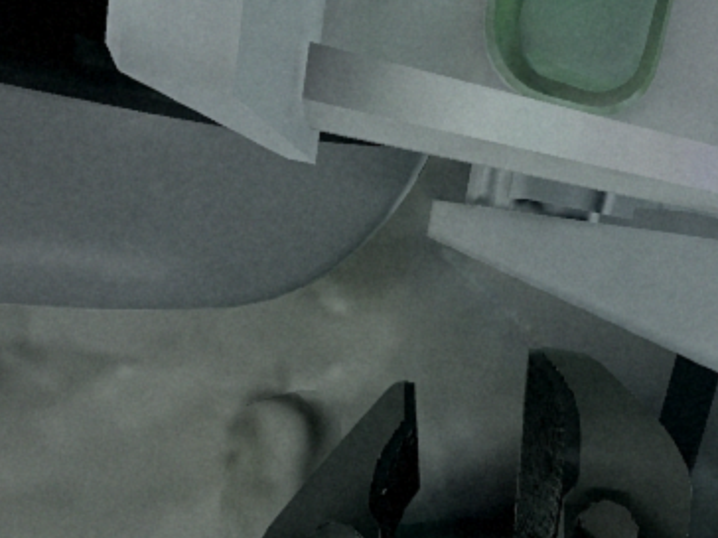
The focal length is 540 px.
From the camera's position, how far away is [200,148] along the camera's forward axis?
1.253 feet

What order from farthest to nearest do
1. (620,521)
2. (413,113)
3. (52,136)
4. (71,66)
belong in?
(71,66) > (52,136) > (413,113) > (620,521)

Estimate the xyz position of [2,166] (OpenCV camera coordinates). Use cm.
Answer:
(-20.2, -5.9, 37.4)

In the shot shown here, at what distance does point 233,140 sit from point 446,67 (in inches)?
7.58

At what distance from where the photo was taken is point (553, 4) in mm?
203

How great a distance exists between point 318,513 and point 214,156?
0.322 m

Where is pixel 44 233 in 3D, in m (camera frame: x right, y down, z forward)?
(-0.190, -0.021, 0.391)

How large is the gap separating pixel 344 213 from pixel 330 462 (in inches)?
12.82

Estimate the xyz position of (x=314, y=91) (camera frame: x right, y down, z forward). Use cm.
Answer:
(-1.0, -4.8, 15.5)

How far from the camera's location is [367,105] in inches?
6.16

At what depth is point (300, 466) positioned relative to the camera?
754mm

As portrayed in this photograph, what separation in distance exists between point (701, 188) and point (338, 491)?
15.3cm

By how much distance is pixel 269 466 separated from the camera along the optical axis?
75.1cm

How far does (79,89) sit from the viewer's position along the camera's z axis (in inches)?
14.54

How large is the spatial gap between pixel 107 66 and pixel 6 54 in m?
0.216

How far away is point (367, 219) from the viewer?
1.417ft

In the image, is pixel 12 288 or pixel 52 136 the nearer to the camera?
pixel 52 136

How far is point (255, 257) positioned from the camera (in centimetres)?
41.3

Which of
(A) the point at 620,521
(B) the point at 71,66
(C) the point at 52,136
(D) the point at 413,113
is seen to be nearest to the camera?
(A) the point at 620,521

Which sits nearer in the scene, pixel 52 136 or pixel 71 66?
pixel 52 136

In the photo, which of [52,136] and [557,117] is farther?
[52,136]

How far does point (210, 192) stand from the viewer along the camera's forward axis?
39.0cm

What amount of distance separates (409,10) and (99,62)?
459mm
